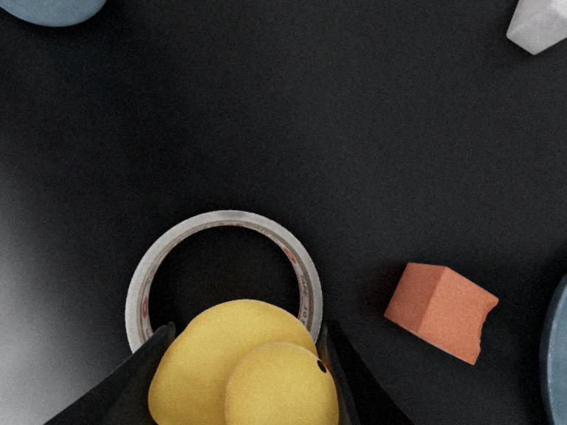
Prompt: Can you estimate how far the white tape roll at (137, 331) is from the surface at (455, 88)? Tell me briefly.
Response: Looks like 22.6 cm.

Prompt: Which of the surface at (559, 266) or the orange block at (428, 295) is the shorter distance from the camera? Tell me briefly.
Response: The orange block at (428, 295), I think.

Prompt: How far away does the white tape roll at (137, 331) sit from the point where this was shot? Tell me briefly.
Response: 13.8 cm, roughly.

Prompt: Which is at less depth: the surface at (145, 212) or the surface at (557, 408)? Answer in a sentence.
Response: The closer one is the surface at (145, 212).

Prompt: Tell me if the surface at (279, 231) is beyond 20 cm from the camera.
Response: no

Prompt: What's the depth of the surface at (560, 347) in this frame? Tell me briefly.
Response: 20.2 cm.

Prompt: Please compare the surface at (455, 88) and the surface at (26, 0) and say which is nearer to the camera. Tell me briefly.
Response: The surface at (26, 0), it seems.

